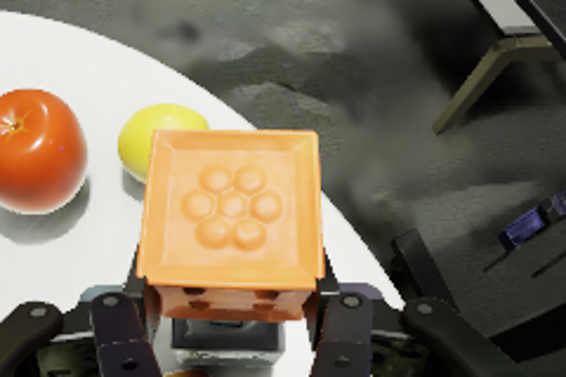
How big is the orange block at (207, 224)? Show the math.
Physical size ≈ 5.4 cm
Edges: (141, 223), (322, 227)
Size in pixels = √((322 - 141)² + (227 - 223)²) = 181 px
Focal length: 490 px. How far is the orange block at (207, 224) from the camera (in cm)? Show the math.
Distance = focal length × physical size / size in pixels = 490 × 5.4 / 181 = 14.6 cm
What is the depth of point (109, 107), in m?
0.359
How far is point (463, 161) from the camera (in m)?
1.200
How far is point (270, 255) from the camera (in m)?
0.143
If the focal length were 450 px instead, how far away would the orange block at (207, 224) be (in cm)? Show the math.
Distance = focal length × physical size / size in pixels = 450 × 5.4 / 181 = 13.4 cm
